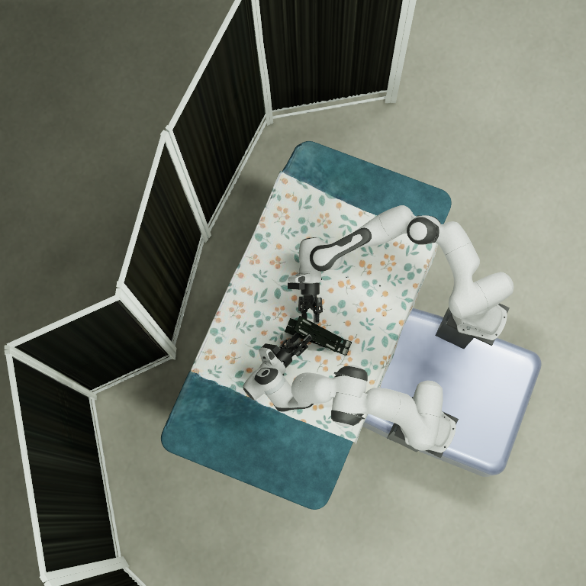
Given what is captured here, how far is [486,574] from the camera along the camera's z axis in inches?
194.43

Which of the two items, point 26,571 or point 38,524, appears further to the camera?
point 26,571

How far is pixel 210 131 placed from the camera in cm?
440.2

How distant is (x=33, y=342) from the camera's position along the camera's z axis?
377.4 cm

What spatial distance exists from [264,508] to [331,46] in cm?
209.5

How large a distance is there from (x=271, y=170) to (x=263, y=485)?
1705mm

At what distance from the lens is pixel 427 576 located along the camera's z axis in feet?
16.212

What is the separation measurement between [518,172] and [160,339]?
1.956 m

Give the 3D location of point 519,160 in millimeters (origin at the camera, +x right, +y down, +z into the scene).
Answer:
(1106, -647, 5328)

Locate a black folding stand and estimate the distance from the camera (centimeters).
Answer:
[318,331], 435.7 centimeters

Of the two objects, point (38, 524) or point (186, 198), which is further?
point (186, 198)

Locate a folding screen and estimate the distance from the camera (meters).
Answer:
[236,91], 4.502 meters

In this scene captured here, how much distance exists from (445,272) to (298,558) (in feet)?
4.956

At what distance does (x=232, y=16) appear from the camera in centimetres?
391.5

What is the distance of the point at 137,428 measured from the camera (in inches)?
200.77

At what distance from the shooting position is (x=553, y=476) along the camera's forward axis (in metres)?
5.020

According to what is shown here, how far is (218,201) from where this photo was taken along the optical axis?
512.9 centimetres

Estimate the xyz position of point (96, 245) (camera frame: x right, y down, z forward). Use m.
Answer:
(-0.952, -0.231, 5.281)
